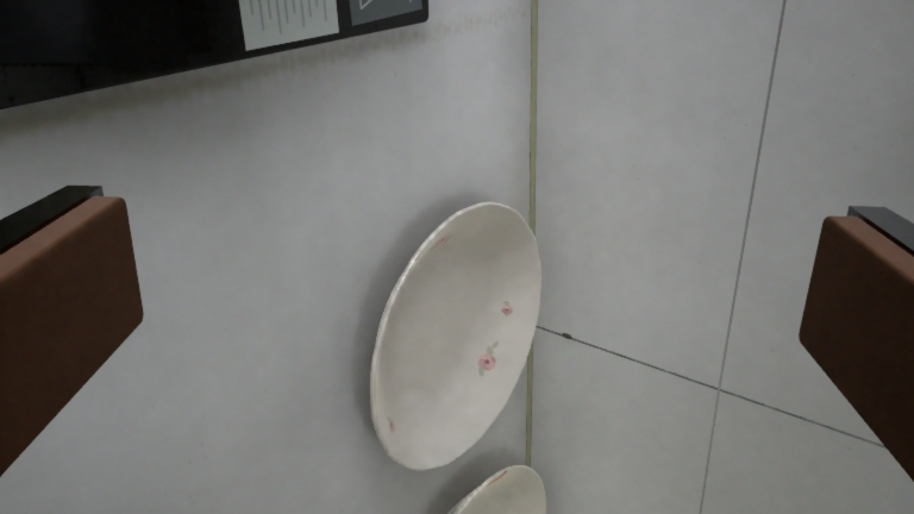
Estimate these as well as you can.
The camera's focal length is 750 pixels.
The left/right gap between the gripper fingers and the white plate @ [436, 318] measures 2.8 cm left.
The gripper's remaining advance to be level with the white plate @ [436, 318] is 39.0 cm.
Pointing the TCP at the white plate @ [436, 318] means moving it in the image down.
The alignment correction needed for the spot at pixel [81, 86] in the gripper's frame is 15.2 cm left and 1.6 cm down.
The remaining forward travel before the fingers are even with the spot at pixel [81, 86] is 21.1 cm.
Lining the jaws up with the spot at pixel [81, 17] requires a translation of 14.9 cm left and 0.9 cm up.
